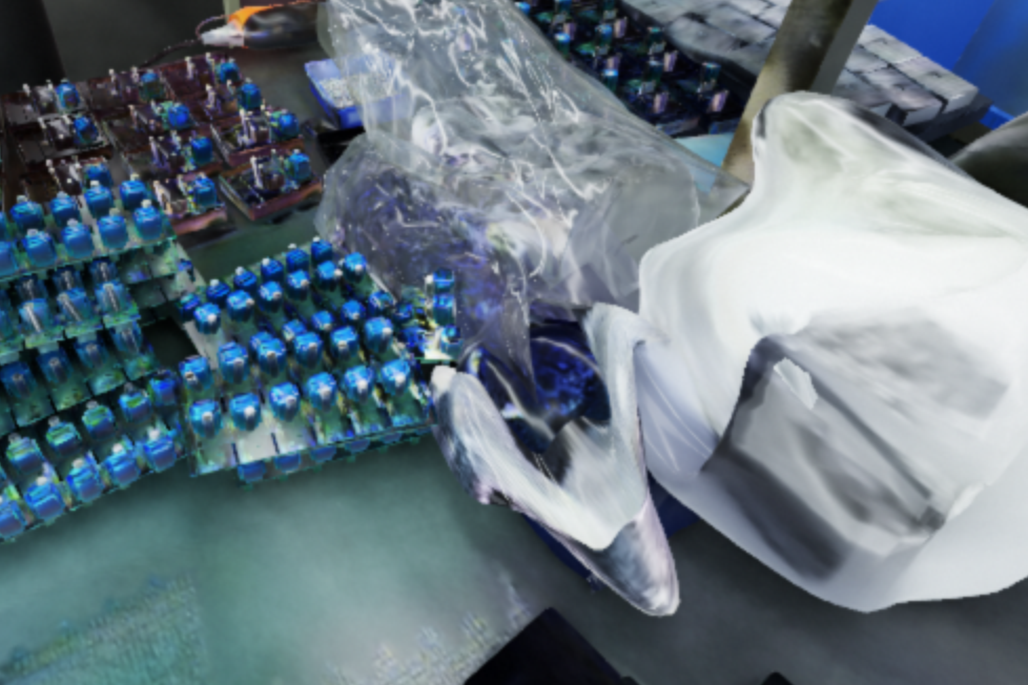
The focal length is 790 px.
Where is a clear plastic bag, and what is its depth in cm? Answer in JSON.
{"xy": [383, 219], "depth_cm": 77.1}
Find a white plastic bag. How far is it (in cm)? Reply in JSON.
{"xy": [913, 450], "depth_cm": 50.9}
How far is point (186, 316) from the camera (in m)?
0.73
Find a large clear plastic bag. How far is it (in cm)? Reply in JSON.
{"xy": [453, 36], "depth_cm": 80.1}
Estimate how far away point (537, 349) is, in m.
0.70
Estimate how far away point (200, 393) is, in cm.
60.9
